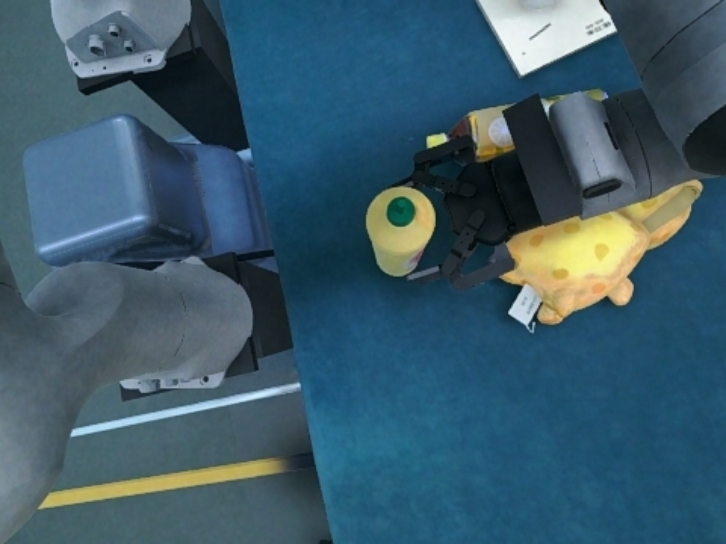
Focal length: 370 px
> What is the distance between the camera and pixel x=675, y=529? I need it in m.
0.441 m
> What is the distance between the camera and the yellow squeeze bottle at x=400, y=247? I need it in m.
0.308 m
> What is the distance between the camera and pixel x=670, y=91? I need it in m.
0.217 m
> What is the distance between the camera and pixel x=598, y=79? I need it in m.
0.508 m
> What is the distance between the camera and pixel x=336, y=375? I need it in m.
0.490 m
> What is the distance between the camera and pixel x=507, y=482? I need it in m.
0.459 m
